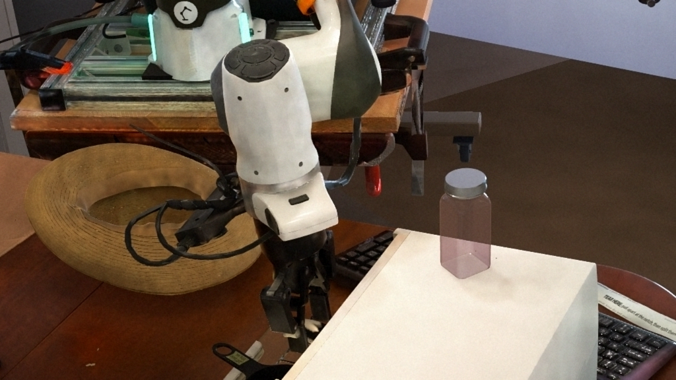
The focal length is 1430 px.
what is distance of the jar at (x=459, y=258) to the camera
About 1.46 m
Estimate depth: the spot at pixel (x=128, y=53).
About 2.36 m
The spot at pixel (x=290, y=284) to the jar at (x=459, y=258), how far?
About 0.20 m
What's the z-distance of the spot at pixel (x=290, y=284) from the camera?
About 1.55 m
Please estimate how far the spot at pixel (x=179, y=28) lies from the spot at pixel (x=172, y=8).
About 0.03 m
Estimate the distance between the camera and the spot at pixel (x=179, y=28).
About 2.13 m
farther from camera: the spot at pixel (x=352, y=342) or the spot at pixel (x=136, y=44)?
The spot at pixel (x=136, y=44)
